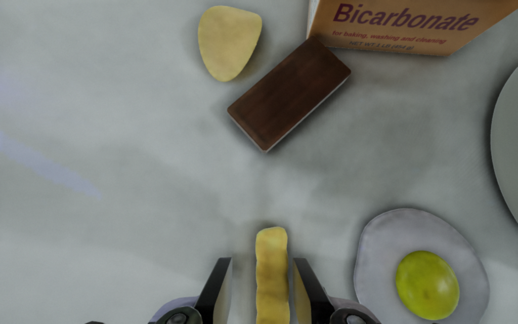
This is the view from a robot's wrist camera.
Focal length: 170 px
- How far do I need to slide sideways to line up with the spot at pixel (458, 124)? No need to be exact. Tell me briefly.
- Best guess: 12 cm to the right.
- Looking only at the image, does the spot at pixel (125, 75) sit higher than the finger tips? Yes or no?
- Yes.
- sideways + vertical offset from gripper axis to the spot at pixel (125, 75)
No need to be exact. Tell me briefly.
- It's 9 cm to the left and 11 cm up.
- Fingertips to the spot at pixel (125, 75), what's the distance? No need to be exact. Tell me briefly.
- approx 14 cm
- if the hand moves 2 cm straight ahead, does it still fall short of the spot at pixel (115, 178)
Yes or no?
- no
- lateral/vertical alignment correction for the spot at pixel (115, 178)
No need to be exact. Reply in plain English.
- 9 cm to the left and 5 cm up to line up with the spot at pixel (115, 178).
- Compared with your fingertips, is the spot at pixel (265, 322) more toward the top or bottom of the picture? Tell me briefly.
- The spot at pixel (265, 322) is nearer the bottom of the picture than the fingertips.
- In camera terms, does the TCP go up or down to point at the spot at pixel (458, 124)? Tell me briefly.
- Go up to aim at the spot at pixel (458, 124).
